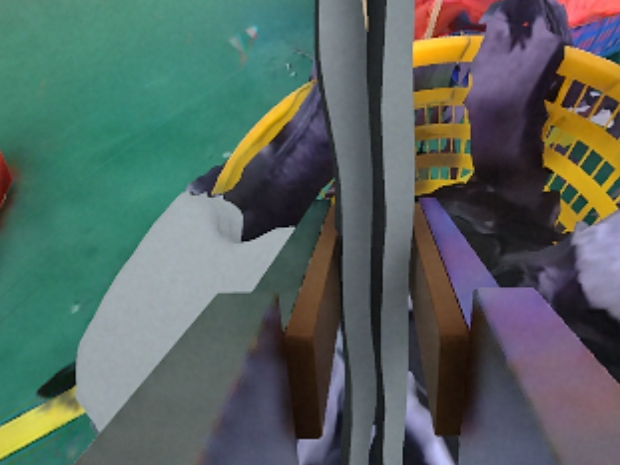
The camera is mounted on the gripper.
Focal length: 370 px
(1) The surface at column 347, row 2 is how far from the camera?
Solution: Roughly 2.4 inches
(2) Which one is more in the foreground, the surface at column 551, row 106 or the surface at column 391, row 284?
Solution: The surface at column 391, row 284
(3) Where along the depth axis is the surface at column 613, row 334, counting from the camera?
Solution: Roughly 11.5 inches
